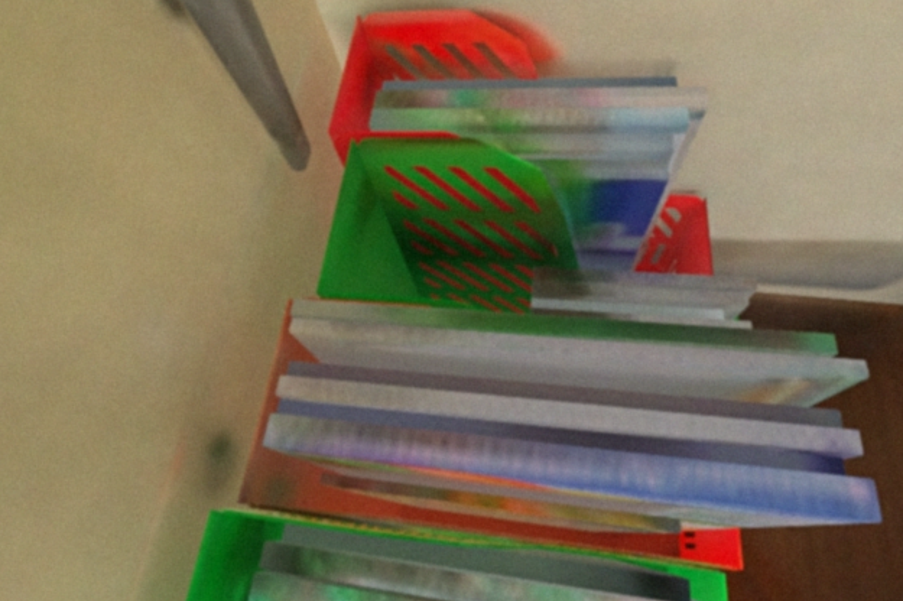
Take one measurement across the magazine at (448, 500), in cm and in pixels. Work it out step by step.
Real size: about 16.4 cm
Edges: (320, 484), (681, 531)
Size in pixels = sqrt((681 - 320)^2 + (531 - 484)^2) = 364 px
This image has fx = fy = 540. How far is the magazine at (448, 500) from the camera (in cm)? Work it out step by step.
Distance = focal length * real size / size in pixels = 540 * 16.4 / 364 = 24.3 cm
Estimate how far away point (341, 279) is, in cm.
29.0
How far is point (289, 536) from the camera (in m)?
0.279
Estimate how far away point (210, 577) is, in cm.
22.5
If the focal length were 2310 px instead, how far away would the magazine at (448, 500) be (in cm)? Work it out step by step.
Distance = focal length * real size / size in pixels = 2310 * 16.4 / 364 = 104.1 cm
